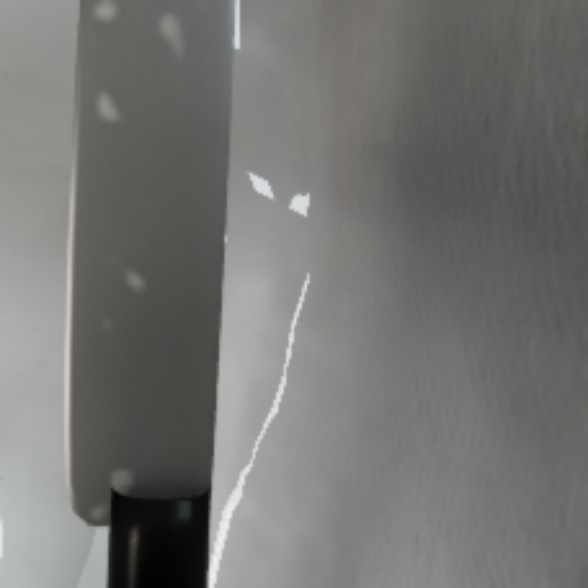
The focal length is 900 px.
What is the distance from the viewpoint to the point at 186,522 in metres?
0.089

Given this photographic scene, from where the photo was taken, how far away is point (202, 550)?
0.300 ft

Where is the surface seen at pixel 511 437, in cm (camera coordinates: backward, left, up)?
(-13.7, -3.1, -2.1)

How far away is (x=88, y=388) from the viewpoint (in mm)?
86

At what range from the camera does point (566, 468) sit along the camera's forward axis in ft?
0.411

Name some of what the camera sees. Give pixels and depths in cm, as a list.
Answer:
- black handled knife [156,457]: 9.0 cm

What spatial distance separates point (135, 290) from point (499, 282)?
0.073 m

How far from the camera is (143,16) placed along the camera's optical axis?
0.077m

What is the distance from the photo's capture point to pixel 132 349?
0.086 metres

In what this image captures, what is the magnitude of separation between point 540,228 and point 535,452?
31mm

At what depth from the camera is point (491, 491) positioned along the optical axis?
0.462 feet

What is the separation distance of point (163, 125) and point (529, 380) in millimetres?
75

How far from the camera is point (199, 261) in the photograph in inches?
3.34

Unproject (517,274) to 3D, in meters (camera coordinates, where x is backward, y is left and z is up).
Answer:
(-0.138, -0.032, 0.003)
